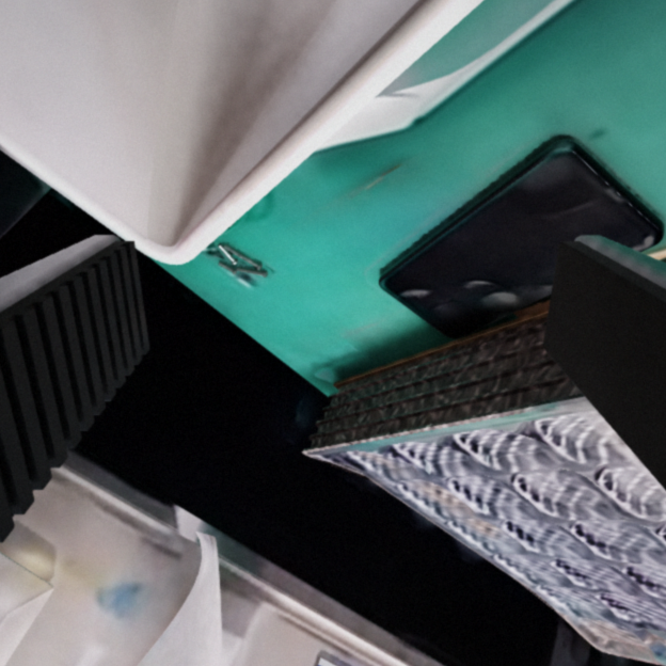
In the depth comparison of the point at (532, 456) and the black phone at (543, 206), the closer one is the black phone at (543, 206).
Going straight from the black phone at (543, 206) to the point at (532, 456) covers 19.1 cm.
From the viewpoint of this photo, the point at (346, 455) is 52.6 cm away.
